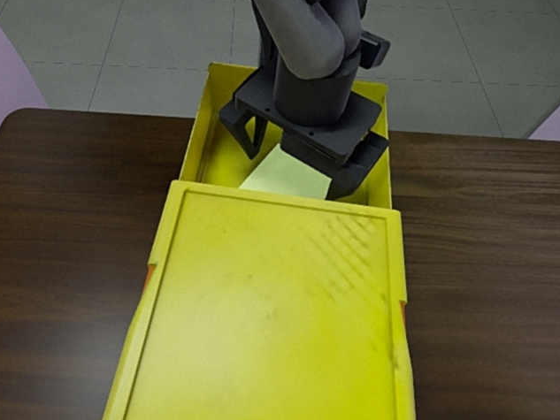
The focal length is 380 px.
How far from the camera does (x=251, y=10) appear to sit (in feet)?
6.853

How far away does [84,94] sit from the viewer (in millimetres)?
1640

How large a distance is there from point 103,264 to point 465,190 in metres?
0.545

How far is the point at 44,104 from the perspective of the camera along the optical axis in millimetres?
727

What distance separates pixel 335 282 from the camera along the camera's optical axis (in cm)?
27.8

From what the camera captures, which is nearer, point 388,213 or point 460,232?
point 388,213

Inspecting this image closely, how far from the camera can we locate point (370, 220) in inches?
12.18

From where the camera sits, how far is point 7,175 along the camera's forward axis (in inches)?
21.20

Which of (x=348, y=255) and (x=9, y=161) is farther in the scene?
(x=9, y=161)

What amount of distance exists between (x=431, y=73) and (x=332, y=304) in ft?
6.416

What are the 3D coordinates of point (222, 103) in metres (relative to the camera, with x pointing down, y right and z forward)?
(-0.121, -0.067, 0.433)

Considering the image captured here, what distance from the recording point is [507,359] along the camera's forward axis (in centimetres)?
48.9

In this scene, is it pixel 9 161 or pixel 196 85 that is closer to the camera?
pixel 9 161

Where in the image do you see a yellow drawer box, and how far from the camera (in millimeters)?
(254, 299), 263 millimeters

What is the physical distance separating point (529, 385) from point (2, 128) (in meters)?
0.823

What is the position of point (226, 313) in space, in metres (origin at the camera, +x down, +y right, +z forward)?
(0.071, -0.037, 0.256)

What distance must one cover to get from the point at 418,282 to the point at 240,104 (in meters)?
0.359

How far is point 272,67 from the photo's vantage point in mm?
328
